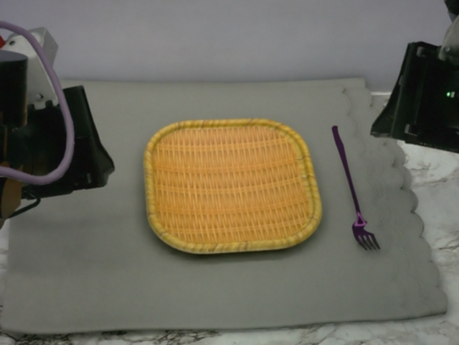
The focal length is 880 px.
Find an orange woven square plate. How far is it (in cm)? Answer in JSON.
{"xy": [264, 177], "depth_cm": 106.3}
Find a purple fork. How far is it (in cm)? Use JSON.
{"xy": [358, 226], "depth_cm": 103.4}
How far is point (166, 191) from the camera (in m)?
1.022
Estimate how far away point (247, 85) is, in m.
1.173
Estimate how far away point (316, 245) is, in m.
1.011
